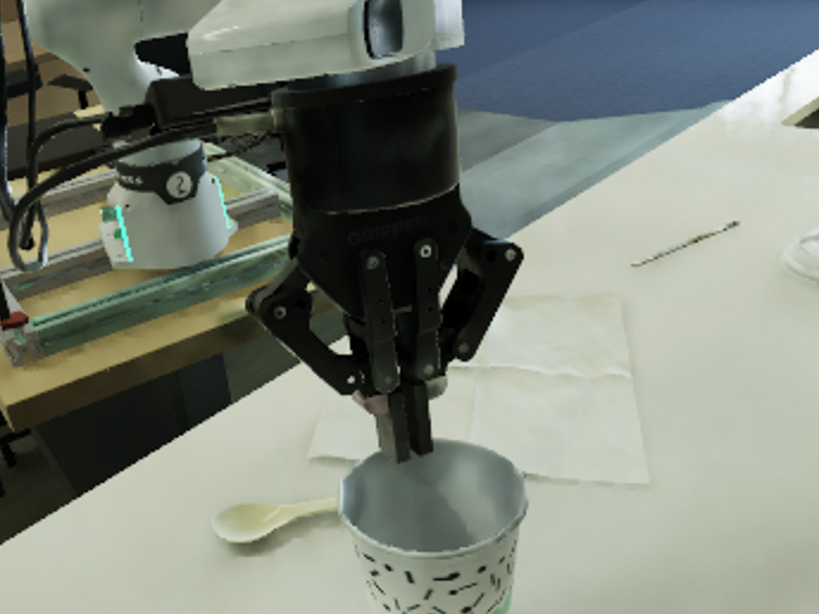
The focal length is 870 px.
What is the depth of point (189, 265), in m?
1.150
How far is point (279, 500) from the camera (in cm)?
60.5
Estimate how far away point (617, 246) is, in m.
0.871
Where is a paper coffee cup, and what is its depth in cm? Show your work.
Pixel: (429, 505)
Opposite edges: (369, 597), (516, 551)
Size in the image = √((516 − 369)² + (597 − 551)²) = 154 px
Actual size ≈ 7.5 cm
Depth = focal length × actual size / size in the image = 870 × 7.5 / 154 = 42.4 cm
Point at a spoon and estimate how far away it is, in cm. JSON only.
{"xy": [236, 529], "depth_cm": 58.0}
